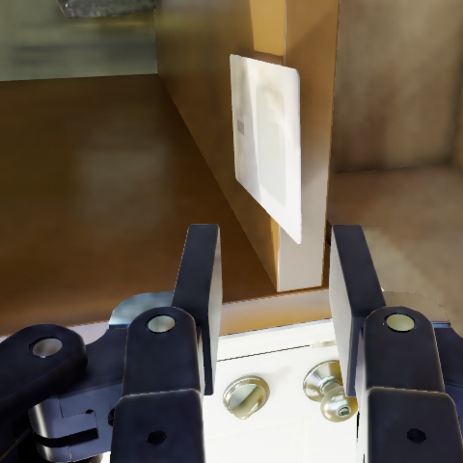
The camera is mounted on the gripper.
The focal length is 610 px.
**Question:** Left of the end effector or right of it, where's the spot at (x=45, y=35)?
**Answer:** Left

**Question:** Along the gripper's forward direction, how far do the fingertips have left to the white card near (x=263, y=177)?
**Answer:** Around 79 mm

**Question:** What's the forward offset of the spot at (x=45, y=35) from the fingertips along the tool axis?
**Answer:** Around 407 mm

**Question:** side-to-side offset of the white card near (x=263, y=177) from fingertips
**Answer:** Left: 4 mm

**Question:** my fingertips and the spot at (x=88, y=148): how far apart?
**Answer:** Around 264 mm

